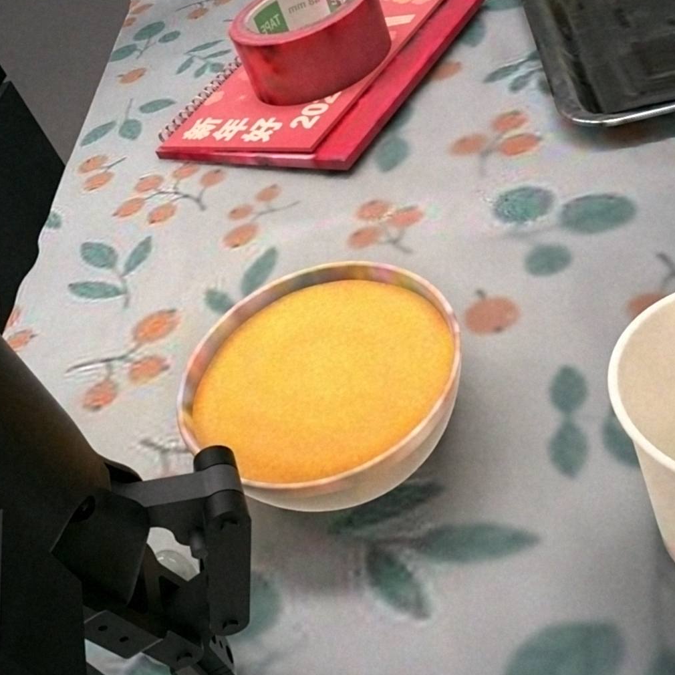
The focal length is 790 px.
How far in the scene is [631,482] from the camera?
11.66 inches

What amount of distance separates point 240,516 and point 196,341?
227 mm

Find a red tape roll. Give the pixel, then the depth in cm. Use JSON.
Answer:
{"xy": [327, 35], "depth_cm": 51.2}

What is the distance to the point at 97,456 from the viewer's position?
20.5cm

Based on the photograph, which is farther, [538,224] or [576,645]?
[538,224]

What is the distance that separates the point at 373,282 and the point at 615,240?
126 millimetres

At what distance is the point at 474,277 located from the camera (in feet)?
1.302

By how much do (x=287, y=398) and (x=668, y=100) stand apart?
0.268 m

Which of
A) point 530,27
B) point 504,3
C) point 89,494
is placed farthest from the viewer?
point 504,3

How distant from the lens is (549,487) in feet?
1.000

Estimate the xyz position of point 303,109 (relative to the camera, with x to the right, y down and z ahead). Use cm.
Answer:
(-2.3, -15.4, 53.7)

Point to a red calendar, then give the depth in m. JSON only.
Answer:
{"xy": [351, 109], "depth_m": 0.525}

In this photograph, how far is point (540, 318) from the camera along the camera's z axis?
36.5 cm

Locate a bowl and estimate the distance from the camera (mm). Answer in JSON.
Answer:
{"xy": [354, 480], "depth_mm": 275}

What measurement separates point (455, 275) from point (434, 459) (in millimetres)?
112

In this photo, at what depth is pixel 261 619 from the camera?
11.92 inches

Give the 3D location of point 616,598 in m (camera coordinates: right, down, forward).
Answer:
(0.094, 0.088, 0.269)

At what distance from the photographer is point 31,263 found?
78.3 centimetres

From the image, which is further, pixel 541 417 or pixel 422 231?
pixel 422 231

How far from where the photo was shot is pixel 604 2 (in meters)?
0.543
